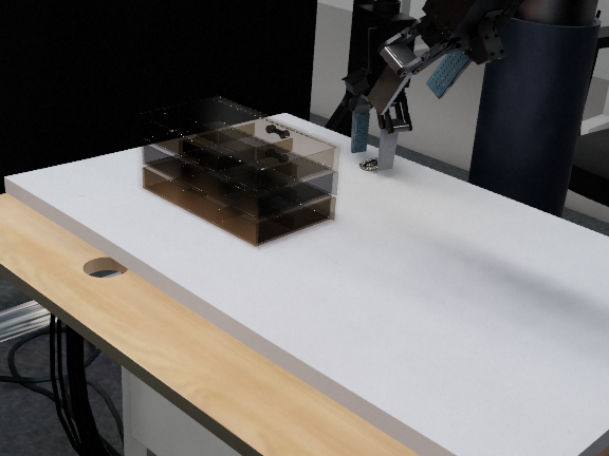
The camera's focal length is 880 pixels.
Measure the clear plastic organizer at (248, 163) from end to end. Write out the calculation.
True span ≈ 27.1 cm
Edge pixels: (136, 133), (338, 212)
Span in pixels = √((338 - 136)² + (212 - 133)²) = 217 px
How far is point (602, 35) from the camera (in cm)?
194.5
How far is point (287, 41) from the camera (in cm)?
263.0
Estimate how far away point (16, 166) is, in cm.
211.2
